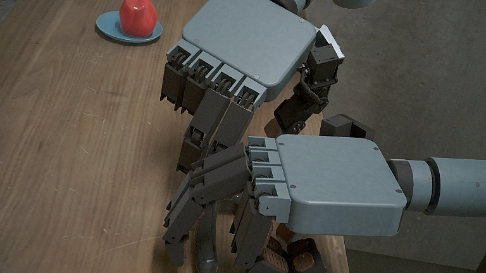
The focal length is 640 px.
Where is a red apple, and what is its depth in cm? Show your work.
Pixel: (138, 19)
Edge pixels: (119, 18), (156, 18)
Apparent span = 156 − 119 = 37 px
Physical span ≈ 5.4 cm
Distance = focal length × physical span ÷ apparent span = 640 × 5.4 ÷ 37 = 93.4 cm
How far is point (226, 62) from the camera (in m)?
0.585
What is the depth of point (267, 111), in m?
0.847
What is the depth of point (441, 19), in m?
1.556
